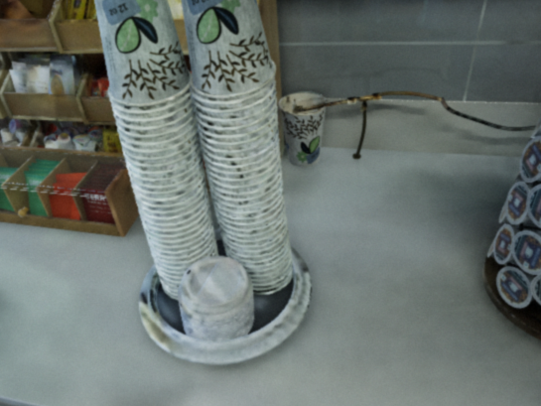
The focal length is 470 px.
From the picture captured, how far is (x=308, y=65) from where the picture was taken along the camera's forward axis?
850mm

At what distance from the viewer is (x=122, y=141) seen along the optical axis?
1.654 ft

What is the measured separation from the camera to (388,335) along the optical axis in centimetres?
60.8

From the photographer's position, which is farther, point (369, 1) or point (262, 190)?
point (369, 1)

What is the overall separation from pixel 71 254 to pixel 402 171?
23.32 inches

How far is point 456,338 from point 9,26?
2.639ft

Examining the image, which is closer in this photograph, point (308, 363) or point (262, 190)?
point (262, 190)

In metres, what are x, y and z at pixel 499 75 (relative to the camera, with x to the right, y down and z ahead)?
(0.375, -0.209, 0.799)

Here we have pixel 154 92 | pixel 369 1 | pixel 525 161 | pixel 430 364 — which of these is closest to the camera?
pixel 154 92

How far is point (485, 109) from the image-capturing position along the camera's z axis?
32.93 inches

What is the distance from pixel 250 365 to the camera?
0.583m

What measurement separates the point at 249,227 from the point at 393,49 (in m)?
0.439

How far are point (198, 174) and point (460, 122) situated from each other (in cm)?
53.6

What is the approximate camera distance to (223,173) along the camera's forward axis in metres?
0.512

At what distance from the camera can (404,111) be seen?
86.7 centimetres

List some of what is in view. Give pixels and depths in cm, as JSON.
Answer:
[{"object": "wooden tea box", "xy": [24, 199], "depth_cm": 77.2}, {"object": "round tray", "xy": [268, 314], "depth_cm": 62.6}]

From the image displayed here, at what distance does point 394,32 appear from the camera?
2.578 feet

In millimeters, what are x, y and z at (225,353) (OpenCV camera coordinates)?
(-55, 185, 577)
